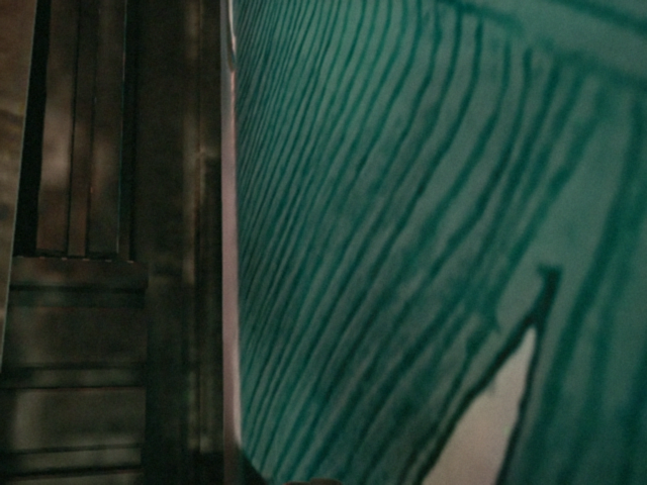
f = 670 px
[request] From where this photo was taken, how far away is the spot at (129,433)?
Options: 25.1 cm | 50.8 cm
[reply] 25.1 cm
[request] How far does the camera sit from the spot at (156,130)?
Options: 44.9 cm | 89.5 cm | 31.8 cm | 63.4 cm
[reply] 31.8 cm
[request] how far apart the spot at (6,95) and the spot at (129,433)
Options: 20.5 cm | 13.4 cm
[reply] 13.4 cm
[request] How distant is the spot at (82,414) from the spot at (132,183)?
Options: 11.5 cm | 5.6 cm
[reply] 11.5 cm
[request] What's the 3D distance the spot at (20,37) to the spot at (156,130)?
Options: 7.6 cm | 3.8 cm
[reply] 7.6 cm
[request] Depth to the spot at (20,37), please.
Options: 8.4 cm | 14.7 cm | 44.9 cm | 25.6 cm
[reply] 25.6 cm
[request] Along the viewing direction, how far away is the spot at (50,117)?
Options: 50.9 cm | 26.5 cm | 13.8 cm | 7.2 cm
[reply] 26.5 cm
[request] Which is farther out, the spot at (132,183) or the spot at (82,414)?
Options: the spot at (82,414) | the spot at (132,183)
[reply] the spot at (132,183)
